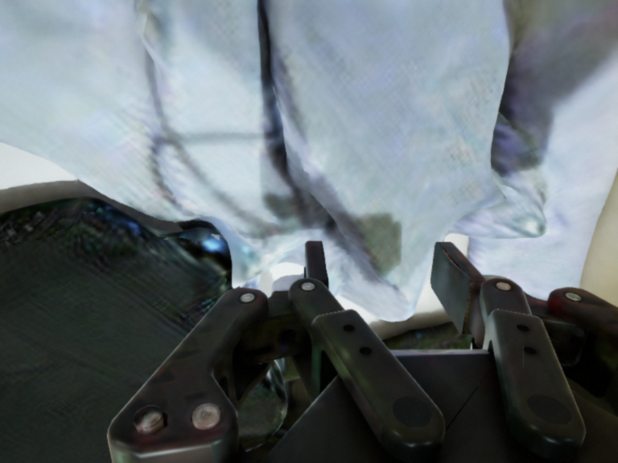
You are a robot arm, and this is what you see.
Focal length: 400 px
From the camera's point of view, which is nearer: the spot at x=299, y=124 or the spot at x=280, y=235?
the spot at x=299, y=124

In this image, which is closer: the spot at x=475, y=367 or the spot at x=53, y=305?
the spot at x=475, y=367

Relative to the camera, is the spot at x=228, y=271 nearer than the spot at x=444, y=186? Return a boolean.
false

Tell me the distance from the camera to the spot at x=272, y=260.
about 238 millimetres

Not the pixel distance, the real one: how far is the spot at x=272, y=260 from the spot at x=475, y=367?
about 158 millimetres

